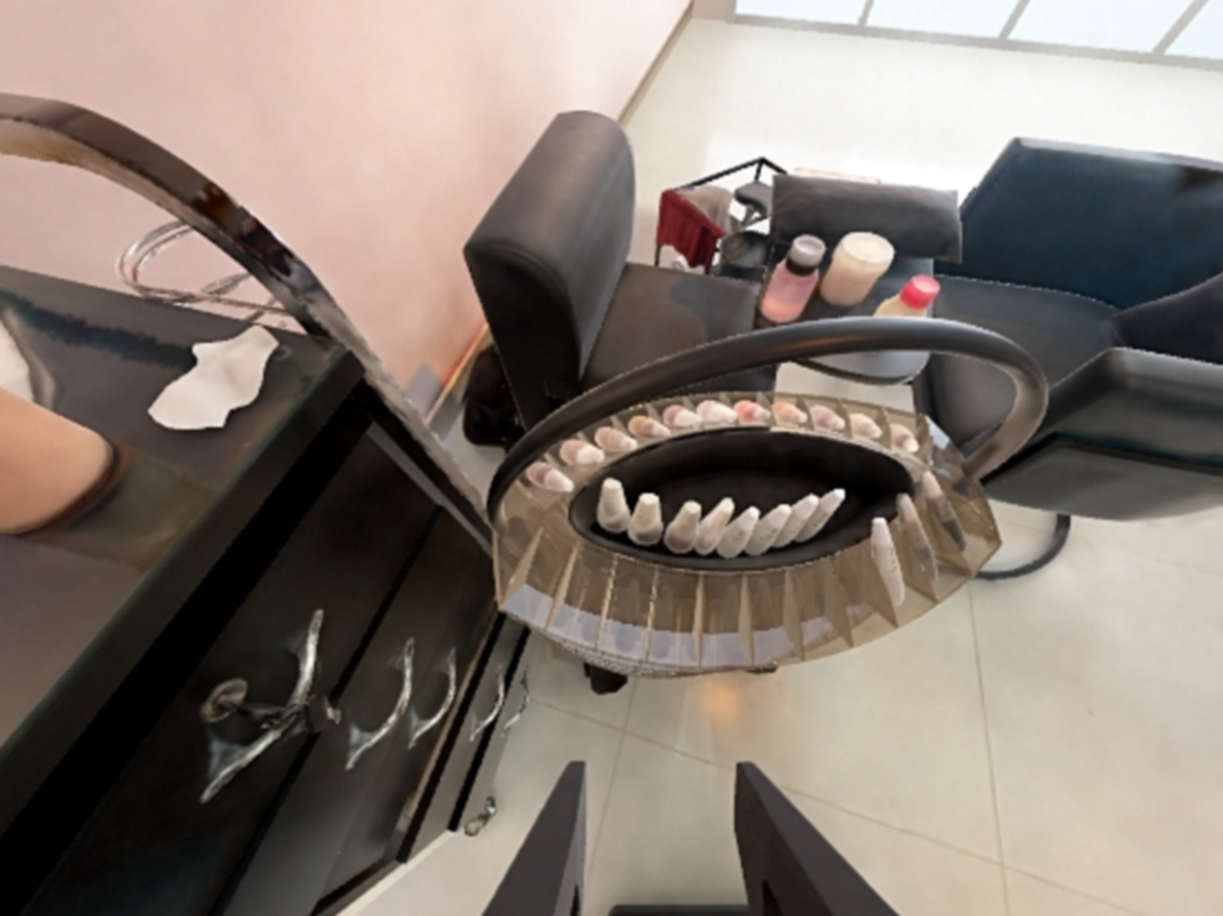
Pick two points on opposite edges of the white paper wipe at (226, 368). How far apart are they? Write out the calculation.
Actual span ≈ 7.3 cm
Edge pixels: (183, 429), (258, 325)
Apparent span = √((258 - 183)² + (429 - 325)²) = 128 px
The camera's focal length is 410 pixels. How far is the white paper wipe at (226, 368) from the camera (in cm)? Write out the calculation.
Distance from the camera = focal length · actual span / apparent span = 410 · 7.3 / 128 = 23.4 cm
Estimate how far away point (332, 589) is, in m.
0.31
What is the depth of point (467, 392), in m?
1.19
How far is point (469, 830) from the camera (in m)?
0.74
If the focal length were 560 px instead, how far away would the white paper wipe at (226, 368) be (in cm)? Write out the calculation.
Distance from the camera = focal length · actual span / apparent span = 560 · 7.3 / 128 = 31.9 cm
